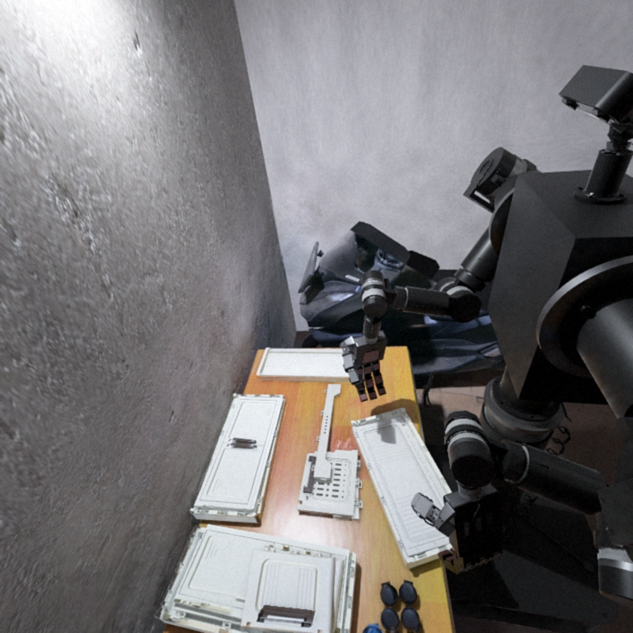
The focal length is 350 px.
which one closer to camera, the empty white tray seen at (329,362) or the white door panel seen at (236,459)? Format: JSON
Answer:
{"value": "white door panel"}
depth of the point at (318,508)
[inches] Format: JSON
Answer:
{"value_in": 43.4}
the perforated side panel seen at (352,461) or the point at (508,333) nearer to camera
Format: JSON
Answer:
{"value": "point at (508,333)"}
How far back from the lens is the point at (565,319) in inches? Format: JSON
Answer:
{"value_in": 19.9}
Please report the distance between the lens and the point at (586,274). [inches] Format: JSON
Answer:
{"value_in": 18.7}
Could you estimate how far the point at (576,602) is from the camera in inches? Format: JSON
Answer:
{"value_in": 41.0}
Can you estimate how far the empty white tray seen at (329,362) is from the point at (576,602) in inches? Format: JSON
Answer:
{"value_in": 44.4}
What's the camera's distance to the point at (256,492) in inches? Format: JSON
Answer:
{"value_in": 44.7}
